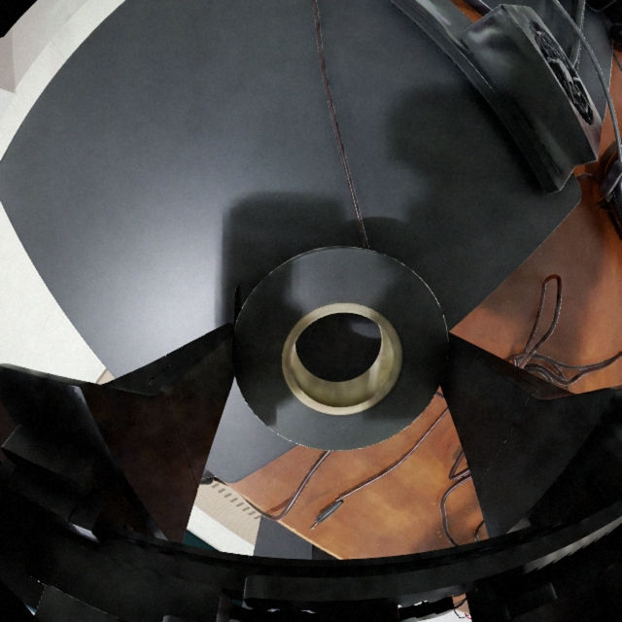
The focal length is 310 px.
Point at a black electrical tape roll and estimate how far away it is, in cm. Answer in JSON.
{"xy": [372, 282], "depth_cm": 9.1}
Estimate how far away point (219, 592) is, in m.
0.030
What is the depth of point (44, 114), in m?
0.112
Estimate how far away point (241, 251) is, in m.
0.130
